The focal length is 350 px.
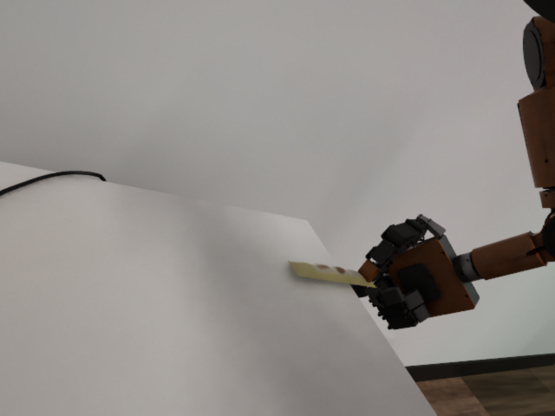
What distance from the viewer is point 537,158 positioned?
1.594 feet

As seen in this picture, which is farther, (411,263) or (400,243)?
(411,263)

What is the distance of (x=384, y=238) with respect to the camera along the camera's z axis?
22.50 inches

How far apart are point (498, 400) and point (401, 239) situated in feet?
5.250

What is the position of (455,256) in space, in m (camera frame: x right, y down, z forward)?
(0.301, 0.081, 0.564)

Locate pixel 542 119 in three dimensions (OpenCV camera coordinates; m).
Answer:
(0.373, -0.123, 0.468)

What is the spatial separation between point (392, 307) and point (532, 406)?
1.691 meters

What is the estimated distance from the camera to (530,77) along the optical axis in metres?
0.517

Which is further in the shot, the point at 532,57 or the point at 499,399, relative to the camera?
the point at 499,399

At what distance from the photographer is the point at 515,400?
164.6 centimetres

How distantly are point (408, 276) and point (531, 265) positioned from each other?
186 millimetres

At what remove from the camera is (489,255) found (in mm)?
510

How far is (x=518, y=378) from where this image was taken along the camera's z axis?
181.1cm

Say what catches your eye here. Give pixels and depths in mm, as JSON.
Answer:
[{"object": "yellow-green packet", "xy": [308, 269], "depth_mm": 523}]

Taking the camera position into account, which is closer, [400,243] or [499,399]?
[400,243]

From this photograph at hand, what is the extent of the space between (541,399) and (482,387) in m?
0.388

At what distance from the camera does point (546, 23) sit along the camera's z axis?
45.4 centimetres

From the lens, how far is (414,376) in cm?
148.0
